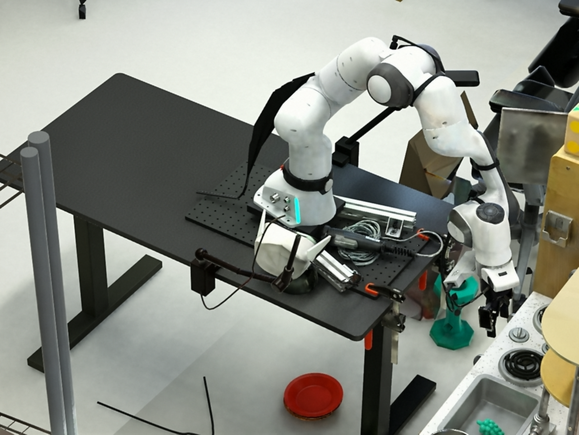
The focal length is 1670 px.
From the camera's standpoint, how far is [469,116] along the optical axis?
509.3 centimetres

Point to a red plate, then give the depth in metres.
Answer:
(305, 393), 4.940 metres

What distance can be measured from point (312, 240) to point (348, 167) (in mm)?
521

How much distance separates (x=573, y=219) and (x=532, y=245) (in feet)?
3.591

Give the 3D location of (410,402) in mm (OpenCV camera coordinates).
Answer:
(356, 544, 4899)

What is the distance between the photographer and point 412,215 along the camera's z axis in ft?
14.531

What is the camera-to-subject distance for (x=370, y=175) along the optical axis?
4.648 metres

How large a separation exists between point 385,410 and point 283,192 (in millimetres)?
751

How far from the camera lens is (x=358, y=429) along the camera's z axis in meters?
4.861

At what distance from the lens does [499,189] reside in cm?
401.9

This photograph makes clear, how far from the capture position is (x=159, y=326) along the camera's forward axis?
519.7 cm

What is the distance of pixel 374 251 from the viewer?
433.8cm

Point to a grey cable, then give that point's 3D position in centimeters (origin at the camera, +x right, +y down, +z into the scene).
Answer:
[357,226], at (18.1, 2.5, 442.0)

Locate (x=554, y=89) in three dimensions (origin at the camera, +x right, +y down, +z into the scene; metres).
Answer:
(0.845, -0.407, 5.305)

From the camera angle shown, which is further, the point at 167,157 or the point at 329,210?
the point at 167,157

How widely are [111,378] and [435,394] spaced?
97.2 centimetres

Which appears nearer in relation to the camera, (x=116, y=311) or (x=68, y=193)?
(x=68, y=193)

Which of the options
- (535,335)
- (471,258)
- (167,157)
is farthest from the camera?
(167,157)

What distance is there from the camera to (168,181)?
4.617 m
